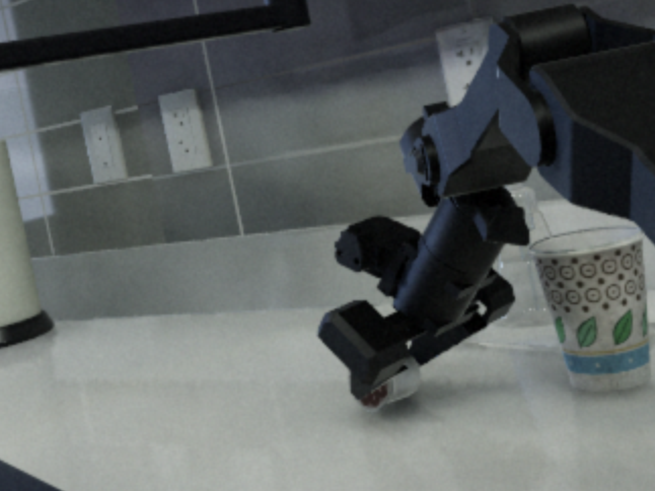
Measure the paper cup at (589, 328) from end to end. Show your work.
Physical span ~ 13.5 cm
Endpoints: (585, 229), (593, 391)
Span in pixels = sqrt((593 - 585)**2 + (391 - 229)**2) = 162 px
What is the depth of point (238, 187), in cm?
142.1
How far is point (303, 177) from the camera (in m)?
1.351
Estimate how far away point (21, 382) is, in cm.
125.9
